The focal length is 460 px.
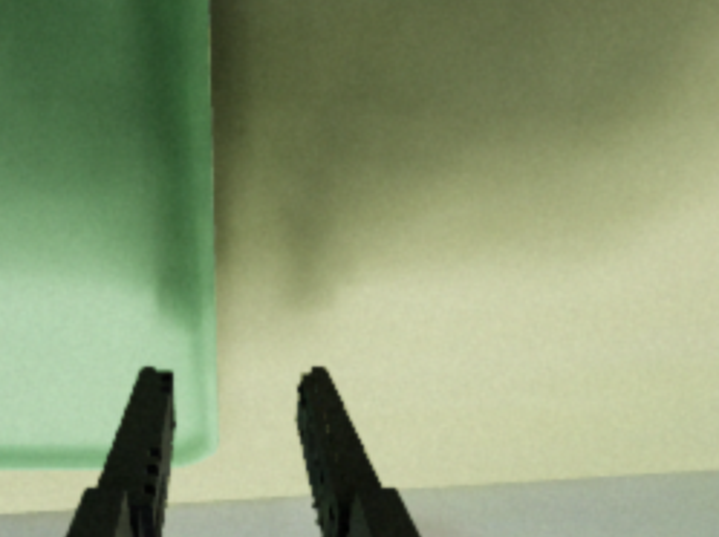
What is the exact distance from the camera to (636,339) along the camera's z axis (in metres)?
0.164

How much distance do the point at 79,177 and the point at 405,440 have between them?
6.46 inches

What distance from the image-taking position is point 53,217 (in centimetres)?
8.2

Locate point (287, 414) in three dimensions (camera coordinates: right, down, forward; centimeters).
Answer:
(-2.9, 5.5, 16.5)

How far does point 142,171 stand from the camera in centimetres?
8.1

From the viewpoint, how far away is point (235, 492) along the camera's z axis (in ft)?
0.722

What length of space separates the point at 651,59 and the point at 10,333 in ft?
0.472

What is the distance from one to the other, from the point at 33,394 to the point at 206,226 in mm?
98

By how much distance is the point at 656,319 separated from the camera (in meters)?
0.157

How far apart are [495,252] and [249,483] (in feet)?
0.544

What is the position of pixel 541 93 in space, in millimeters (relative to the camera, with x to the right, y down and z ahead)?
(26, -28, 95)

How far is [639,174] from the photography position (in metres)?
0.115

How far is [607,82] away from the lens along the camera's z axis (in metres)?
0.097

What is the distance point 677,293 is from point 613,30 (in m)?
0.083

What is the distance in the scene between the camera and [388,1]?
7.7 cm

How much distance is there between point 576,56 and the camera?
92 millimetres

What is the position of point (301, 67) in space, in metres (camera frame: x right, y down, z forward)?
(-0.012, -0.031, 0.080)
